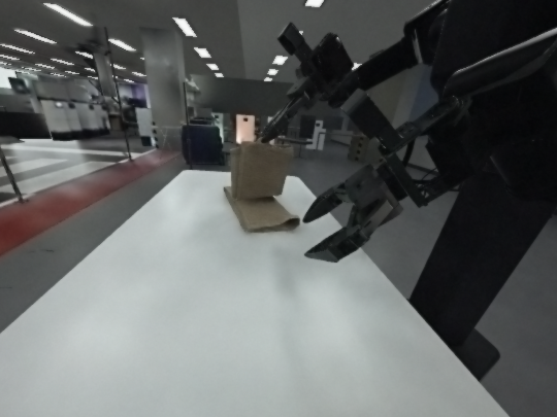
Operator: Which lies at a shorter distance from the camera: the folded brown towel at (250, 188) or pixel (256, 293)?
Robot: pixel (256, 293)
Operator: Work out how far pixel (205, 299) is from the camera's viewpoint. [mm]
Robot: 353 mm
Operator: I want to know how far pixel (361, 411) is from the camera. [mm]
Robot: 222 mm
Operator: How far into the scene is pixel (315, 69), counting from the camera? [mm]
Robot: 615 mm
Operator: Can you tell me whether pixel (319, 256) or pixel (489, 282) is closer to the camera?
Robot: pixel (319, 256)
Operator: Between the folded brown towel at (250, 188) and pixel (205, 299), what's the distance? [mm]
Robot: 441 mm
